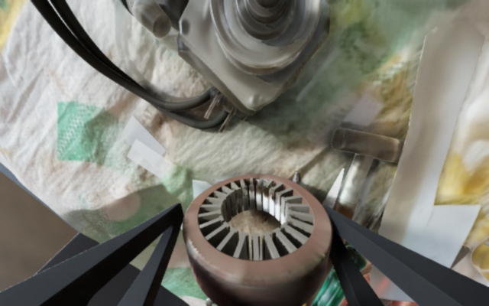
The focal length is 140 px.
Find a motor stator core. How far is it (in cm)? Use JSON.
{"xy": [216, 268], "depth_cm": 6.1}
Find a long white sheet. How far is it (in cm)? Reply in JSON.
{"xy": [424, 141], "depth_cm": 11.1}
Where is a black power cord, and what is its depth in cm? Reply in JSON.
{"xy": [79, 43], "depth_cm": 9.1}
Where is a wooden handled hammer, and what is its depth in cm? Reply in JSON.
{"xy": [382, 151], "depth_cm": 11.5}
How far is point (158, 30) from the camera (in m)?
0.06
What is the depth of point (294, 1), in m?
0.05
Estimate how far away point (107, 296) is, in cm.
27.9
